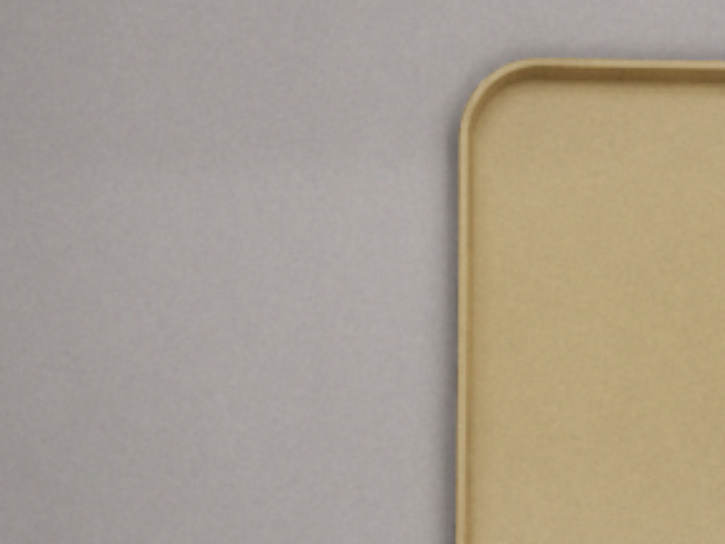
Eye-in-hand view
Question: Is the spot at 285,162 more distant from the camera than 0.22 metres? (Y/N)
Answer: Y.

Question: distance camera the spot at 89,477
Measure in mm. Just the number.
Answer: 338

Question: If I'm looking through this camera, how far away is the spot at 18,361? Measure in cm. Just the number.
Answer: 34.4

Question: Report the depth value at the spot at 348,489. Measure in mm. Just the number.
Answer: 324

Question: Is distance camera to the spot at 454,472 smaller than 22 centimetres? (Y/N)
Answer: N.

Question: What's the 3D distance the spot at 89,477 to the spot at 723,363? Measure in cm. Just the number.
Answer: 27.9

